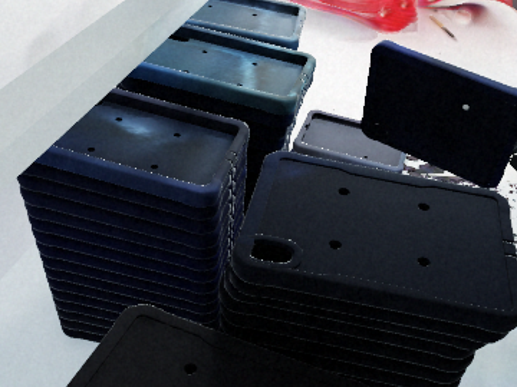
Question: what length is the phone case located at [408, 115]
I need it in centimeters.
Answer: 20 centimeters

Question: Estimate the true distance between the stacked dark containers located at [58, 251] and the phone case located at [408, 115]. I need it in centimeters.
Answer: 46 centimeters

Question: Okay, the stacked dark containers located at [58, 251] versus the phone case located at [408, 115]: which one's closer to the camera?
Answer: The stacked dark containers

